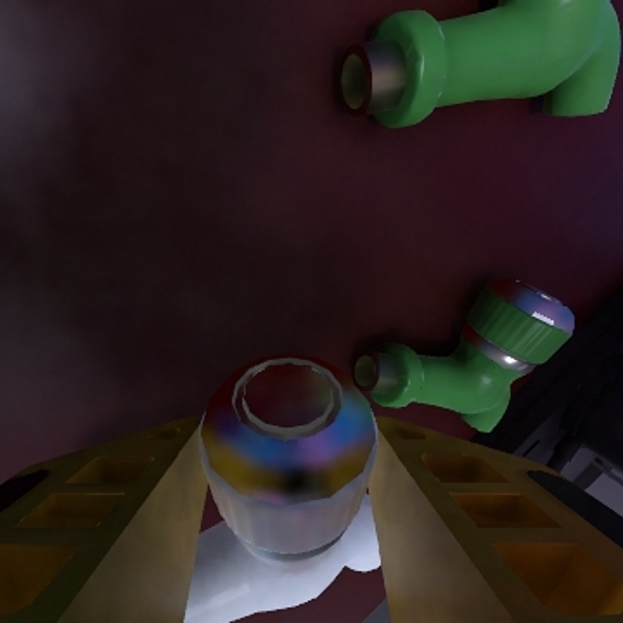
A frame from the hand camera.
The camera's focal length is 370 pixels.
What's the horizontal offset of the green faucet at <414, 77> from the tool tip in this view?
3.4cm right
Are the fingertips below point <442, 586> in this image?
No
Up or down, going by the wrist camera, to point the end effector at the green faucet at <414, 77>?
Up
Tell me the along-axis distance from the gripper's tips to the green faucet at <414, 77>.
Roughly 4.8cm
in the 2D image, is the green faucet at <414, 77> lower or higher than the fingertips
Higher
